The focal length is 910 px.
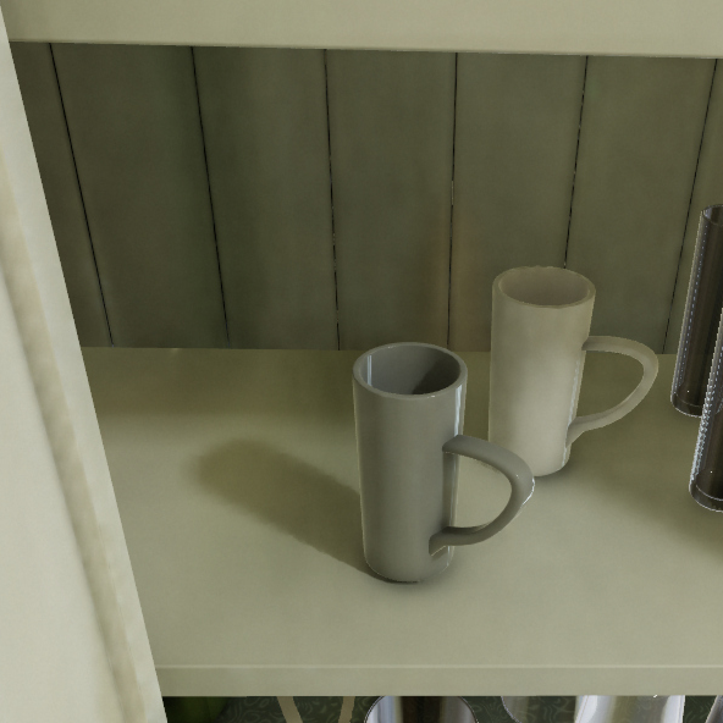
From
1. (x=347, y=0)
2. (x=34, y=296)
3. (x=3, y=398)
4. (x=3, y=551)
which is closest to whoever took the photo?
(x=3, y=551)

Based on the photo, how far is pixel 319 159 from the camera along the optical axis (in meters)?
0.61

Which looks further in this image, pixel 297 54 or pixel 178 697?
pixel 178 697

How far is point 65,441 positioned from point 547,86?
16.23 inches

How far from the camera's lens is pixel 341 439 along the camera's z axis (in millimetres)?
571

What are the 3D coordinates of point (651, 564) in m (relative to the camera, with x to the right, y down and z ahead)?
(0.153, 0.107, 0.459)

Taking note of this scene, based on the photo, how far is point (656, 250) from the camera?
620 mm

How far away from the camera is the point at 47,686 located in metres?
0.22

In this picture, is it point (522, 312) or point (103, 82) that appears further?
point (103, 82)

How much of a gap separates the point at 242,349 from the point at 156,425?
10.8cm

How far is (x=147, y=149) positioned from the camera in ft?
2.01

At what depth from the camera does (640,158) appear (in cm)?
59.1

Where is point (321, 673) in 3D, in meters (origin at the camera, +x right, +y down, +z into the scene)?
(-0.018, 0.144, 0.410)

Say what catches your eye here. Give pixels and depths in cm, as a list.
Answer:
- grey mug [415,409]: 39.6 cm
- white mug [537,396]: 49.6 cm

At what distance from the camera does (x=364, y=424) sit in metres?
0.41

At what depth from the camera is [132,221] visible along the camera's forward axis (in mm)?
636

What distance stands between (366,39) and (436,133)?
325mm

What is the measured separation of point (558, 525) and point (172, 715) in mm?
414
